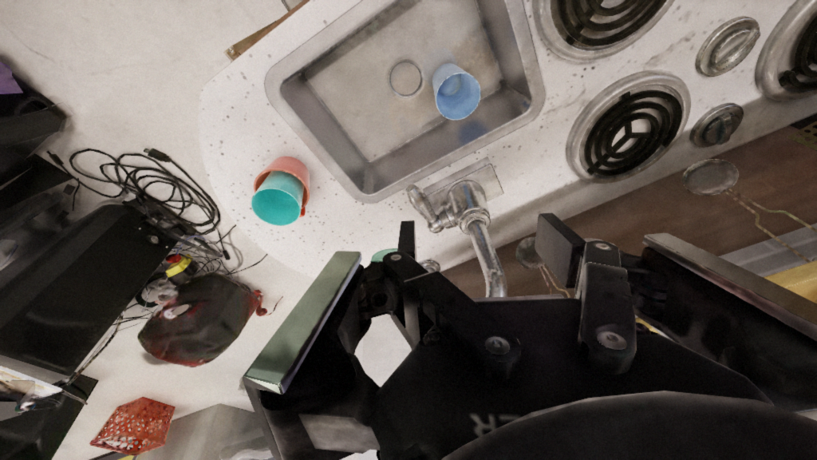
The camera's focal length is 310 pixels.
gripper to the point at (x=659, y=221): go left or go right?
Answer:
right
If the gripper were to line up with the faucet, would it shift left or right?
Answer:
right
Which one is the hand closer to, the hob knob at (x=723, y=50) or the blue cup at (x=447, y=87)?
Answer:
blue cup
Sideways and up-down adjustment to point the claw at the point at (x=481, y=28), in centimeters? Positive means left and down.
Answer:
(-4.3, -12.8)
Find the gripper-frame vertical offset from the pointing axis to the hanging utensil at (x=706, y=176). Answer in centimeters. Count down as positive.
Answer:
+1.9
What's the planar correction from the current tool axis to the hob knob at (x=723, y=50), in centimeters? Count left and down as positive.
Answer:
(-27.4, -10.1)
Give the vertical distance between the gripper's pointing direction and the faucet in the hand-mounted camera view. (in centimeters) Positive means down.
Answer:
+9.5
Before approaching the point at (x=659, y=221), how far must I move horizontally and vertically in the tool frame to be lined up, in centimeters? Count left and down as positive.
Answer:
(-27.6, +8.4)
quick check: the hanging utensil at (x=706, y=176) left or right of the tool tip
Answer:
right
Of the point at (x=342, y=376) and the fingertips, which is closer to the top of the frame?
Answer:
the fingertips
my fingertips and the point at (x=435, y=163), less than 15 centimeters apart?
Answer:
no
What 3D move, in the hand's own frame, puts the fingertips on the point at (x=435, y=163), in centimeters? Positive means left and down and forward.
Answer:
(+0.6, +1.6, +22.1)
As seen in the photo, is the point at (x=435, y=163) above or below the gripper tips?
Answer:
above
